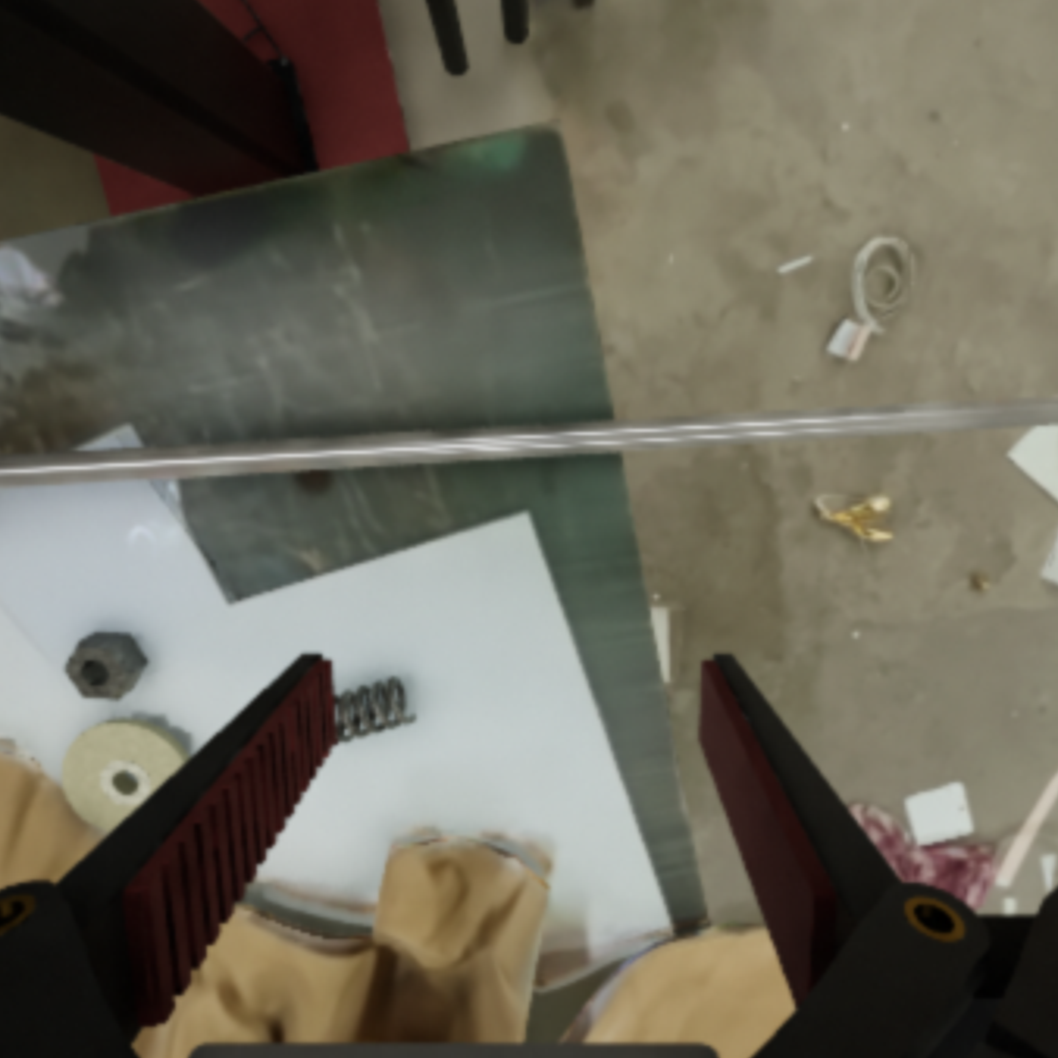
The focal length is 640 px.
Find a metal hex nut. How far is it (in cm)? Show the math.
Pixel: (120, 668)
Opposite edges: (86, 635), (126, 694)
Span in the image = √((126 - 86)² + (694 - 635)²) = 71 px
Physical span ≈ 3.5 cm
Distance = focal length · physical span / span in the image = 640 · 3.5 / 71 = 31.5 cm
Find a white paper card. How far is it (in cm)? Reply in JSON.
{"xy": [1050, 446], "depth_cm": 106.5}
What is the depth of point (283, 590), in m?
0.322
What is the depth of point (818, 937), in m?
0.085
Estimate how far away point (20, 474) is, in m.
0.280
